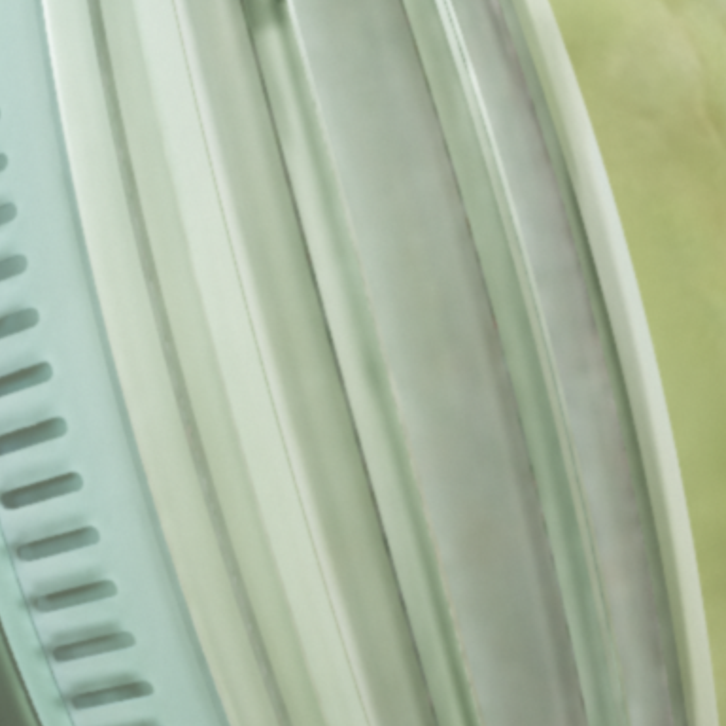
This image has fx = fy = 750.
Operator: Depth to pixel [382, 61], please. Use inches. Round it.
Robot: 5 inches
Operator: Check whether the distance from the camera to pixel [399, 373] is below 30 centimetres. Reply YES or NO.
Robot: YES
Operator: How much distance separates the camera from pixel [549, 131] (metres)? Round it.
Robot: 0.15 metres
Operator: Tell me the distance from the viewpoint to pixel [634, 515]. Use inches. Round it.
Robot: 5 inches
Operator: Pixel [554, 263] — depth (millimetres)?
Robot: 137 millimetres
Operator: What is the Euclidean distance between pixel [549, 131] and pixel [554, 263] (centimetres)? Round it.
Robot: 4 centimetres
